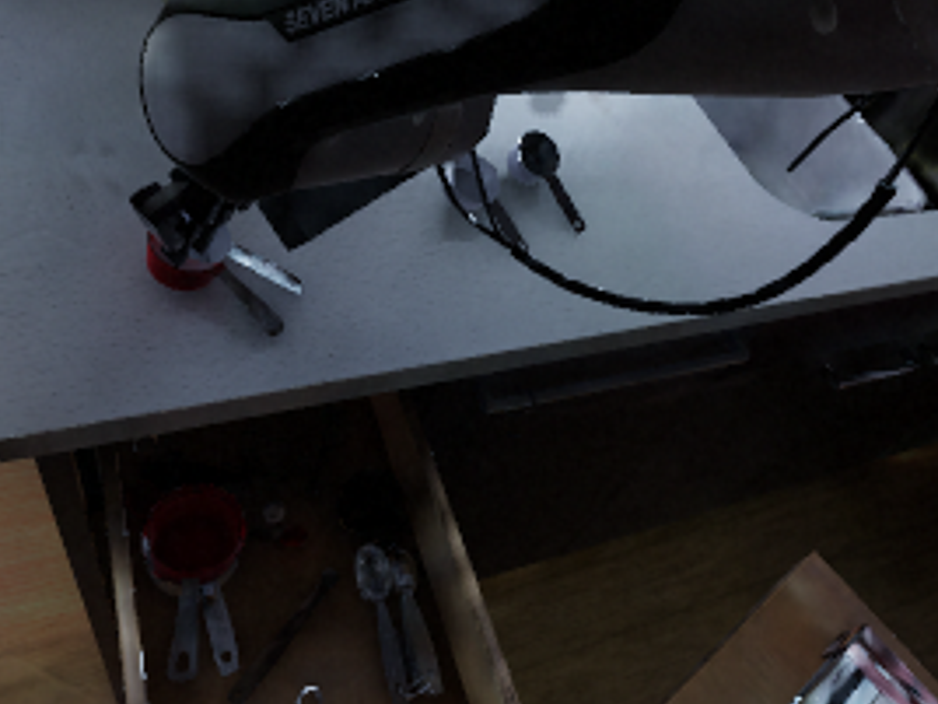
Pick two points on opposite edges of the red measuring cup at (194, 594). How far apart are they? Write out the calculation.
Actual size: about 15.4 cm
Opposite edges: (194, 491), (194, 675)
Size in the image = 675 - 491 = 184 px
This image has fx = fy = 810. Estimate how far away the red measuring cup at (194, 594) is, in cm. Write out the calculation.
Distance = focal length * actual size / size in the image = 810 * 15.4 / 184 = 67.8 cm
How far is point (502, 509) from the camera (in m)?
1.148
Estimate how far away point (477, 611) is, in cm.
64.7
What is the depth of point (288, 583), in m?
0.709
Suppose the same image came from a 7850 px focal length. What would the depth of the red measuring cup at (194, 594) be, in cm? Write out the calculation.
Distance = focal length * actual size / size in the image = 7850 * 15.4 / 184 = 657.0 cm
